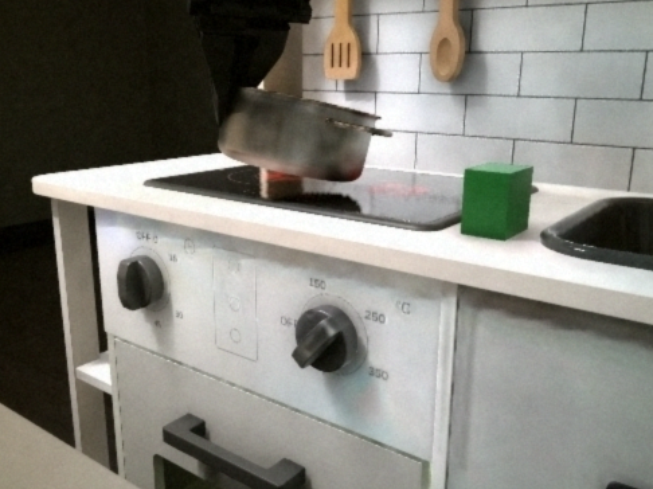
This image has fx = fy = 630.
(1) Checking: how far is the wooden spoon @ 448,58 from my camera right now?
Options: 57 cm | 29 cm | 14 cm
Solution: 57 cm
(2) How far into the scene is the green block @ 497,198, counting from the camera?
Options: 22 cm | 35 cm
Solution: 35 cm
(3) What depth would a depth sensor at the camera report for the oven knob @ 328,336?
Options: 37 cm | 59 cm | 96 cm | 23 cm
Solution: 37 cm
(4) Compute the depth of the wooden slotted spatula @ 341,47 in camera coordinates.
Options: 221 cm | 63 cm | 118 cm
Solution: 63 cm
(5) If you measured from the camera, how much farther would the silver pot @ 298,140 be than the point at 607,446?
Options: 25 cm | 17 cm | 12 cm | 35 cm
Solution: 12 cm
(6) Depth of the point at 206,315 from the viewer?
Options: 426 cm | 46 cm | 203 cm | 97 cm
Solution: 46 cm
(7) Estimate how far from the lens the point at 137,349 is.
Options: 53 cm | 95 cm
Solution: 53 cm
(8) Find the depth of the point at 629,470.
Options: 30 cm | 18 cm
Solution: 30 cm
